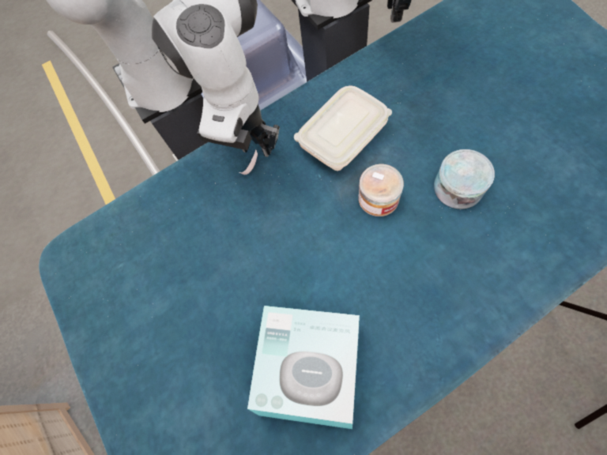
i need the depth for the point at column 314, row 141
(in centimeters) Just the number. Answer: 83.5
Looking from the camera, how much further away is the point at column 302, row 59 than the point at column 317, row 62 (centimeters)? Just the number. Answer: 23.8
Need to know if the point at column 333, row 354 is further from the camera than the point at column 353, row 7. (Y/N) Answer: N
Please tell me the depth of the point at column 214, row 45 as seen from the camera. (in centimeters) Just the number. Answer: 56.7
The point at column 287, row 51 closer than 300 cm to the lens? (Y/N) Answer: Y
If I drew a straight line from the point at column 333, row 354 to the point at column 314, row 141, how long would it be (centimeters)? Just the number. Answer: 42.6
